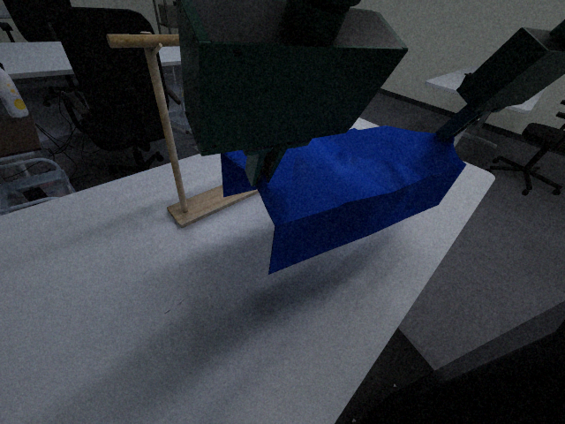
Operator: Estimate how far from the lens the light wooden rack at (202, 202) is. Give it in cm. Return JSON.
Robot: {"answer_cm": 63.9}
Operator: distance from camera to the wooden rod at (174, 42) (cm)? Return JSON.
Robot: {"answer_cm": 37.5}
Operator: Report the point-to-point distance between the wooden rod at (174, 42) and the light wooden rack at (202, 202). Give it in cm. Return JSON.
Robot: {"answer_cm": 35.9}
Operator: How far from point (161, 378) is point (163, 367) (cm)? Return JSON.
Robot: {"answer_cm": 1.4}
